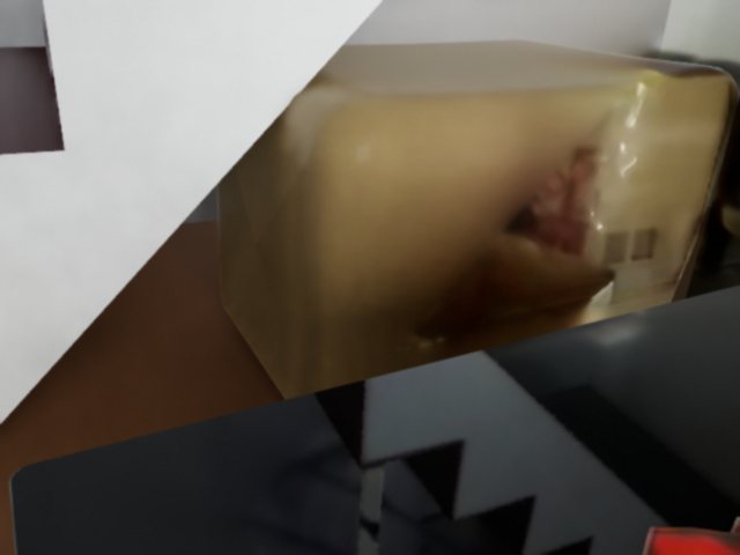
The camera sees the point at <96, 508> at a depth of 0.307 m.
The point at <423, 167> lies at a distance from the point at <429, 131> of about 0.043 m.
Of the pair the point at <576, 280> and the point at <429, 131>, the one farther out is the point at <576, 280>.
